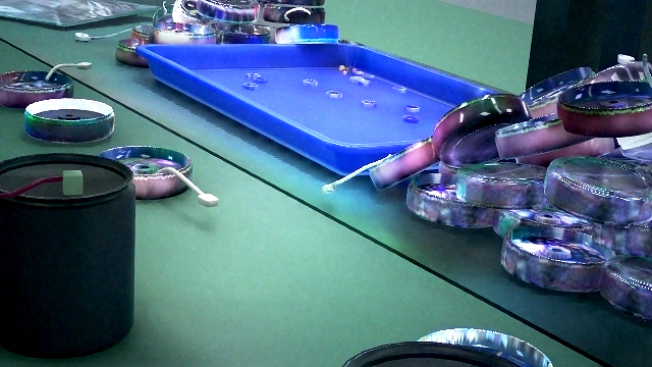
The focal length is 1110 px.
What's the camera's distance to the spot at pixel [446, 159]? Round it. 71 cm
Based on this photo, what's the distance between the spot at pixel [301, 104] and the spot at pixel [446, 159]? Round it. 26 cm
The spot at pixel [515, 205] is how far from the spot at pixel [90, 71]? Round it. 49 cm
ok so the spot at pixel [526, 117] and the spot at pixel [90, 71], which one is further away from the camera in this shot the spot at pixel [90, 71]
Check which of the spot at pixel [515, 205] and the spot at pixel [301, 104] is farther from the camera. the spot at pixel [301, 104]
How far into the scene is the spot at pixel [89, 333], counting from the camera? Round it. 49 cm
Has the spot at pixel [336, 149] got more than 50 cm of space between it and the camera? yes
